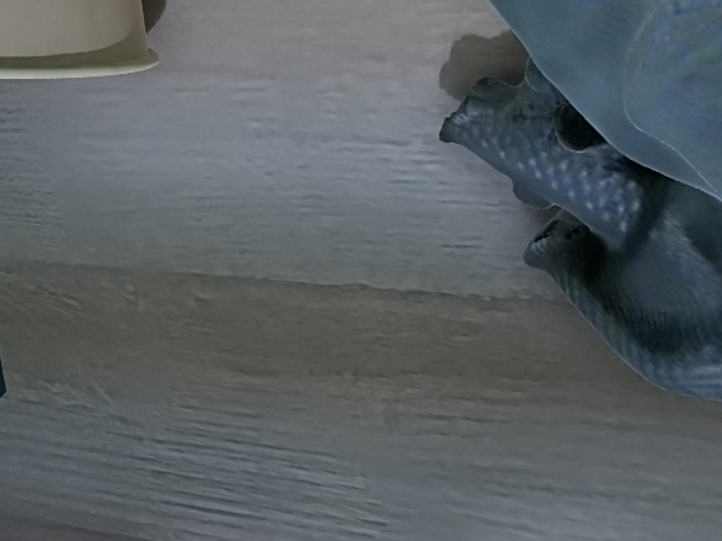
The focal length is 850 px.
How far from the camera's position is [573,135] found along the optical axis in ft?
0.602

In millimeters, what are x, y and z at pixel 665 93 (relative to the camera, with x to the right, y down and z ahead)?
(51, -29, 141)

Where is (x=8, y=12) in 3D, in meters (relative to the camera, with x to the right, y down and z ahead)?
(-0.075, -0.055, 0.185)

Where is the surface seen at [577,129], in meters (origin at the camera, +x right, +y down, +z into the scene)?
(0.047, -0.030, 0.183)

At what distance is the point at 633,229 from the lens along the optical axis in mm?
188

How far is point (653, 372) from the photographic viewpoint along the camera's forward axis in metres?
0.190

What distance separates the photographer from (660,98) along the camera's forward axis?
5.61 inches

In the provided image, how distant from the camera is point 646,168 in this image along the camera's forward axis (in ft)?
0.602

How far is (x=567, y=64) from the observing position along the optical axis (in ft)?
0.522

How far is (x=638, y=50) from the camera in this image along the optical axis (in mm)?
146

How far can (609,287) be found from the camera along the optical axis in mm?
199

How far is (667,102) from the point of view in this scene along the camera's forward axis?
14.2 cm
